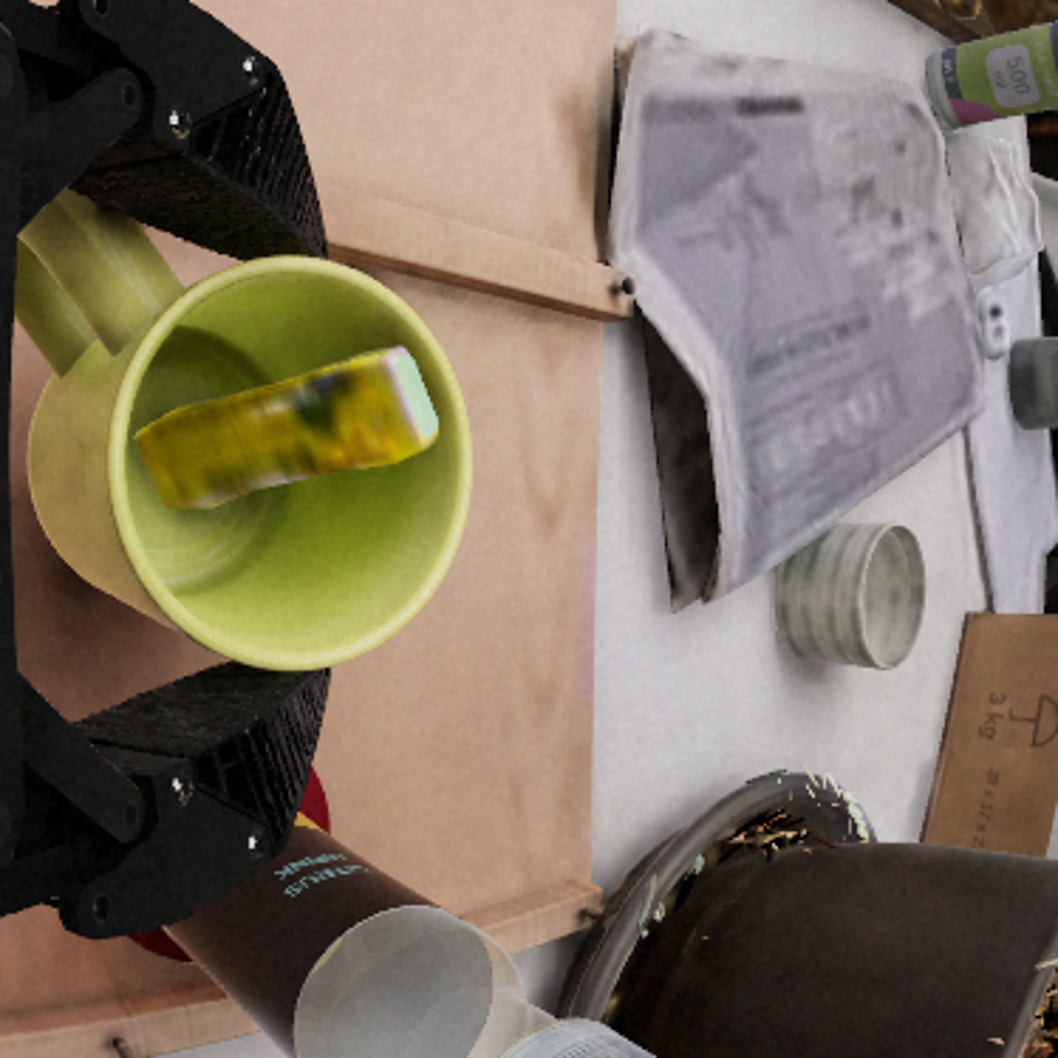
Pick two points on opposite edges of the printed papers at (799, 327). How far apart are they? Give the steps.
Real size ≈ 26.7 cm
Endpoints: (749, 54), (836, 522)
Size in the image = √((836 − 749)² + (522 − 54)²) = 476 px
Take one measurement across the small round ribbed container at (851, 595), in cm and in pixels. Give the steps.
Real size ≈ 7.9 cm
Endpoints: (851, 521), (851, 664)
Size in the image = 664 − 521 = 143 px
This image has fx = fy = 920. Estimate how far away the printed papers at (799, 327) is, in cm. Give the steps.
Distance from the camera = focal length × real size ÷ size in the image = 920 × 26.7 ÷ 476 = 51.6 cm
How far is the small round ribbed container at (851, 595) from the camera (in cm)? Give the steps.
Distance from the camera = focal length × real size ÷ size in the image = 920 × 7.9 ÷ 143 = 50.8 cm
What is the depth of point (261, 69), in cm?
13.8
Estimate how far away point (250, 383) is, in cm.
24.0
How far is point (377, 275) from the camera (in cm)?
32.0
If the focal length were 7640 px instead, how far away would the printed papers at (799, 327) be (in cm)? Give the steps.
Distance from the camera = focal length × real size ÷ size in the image = 7640 × 26.7 ÷ 476 = 428.5 cm
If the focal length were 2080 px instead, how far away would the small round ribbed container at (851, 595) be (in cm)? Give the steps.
Distance from the camera = focal length × real size ÷ size in the image = 2080 × 7.9 ÷ 143 = 114.9 cm
